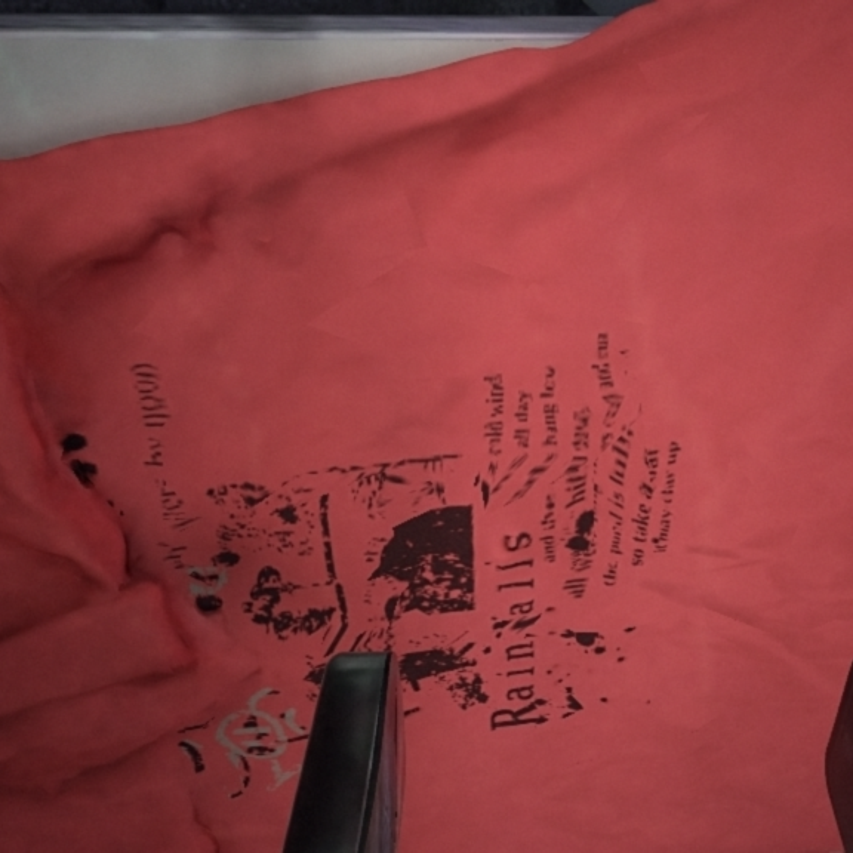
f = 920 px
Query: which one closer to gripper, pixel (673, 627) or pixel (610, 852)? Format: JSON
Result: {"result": "pixel (673, 627)"}
